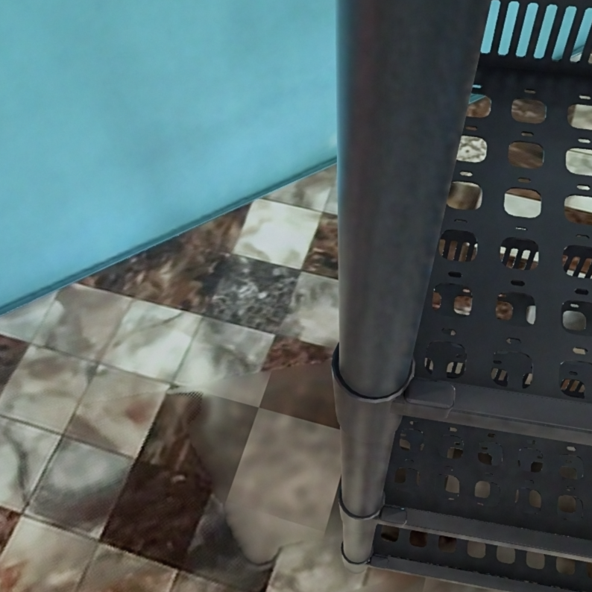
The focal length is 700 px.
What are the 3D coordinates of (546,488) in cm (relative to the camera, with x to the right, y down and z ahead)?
(12.3, 9.5, 33.8)

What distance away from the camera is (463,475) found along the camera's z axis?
34.4 cm

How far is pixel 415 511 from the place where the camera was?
306 mm

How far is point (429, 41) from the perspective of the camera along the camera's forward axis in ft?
0.244

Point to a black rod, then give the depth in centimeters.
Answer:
(398,136), 8.8 centimeters

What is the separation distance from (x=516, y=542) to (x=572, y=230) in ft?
0.475

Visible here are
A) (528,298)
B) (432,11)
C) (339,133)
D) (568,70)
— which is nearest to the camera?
(432,11)

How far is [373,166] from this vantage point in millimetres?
94

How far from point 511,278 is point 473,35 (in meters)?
0.155

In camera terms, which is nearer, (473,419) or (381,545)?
(473,419)

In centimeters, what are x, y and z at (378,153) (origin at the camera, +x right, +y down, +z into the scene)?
(1.1, -1.8, 9.1)

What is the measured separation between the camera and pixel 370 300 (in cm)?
12.7

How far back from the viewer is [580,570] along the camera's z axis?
1.507ft

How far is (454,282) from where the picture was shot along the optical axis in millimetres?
223

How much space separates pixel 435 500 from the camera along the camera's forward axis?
0.339m

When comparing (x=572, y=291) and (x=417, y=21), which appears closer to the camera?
(x=417, y=21)

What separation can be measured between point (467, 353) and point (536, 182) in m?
0.070

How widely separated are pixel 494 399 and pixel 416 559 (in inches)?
13.35
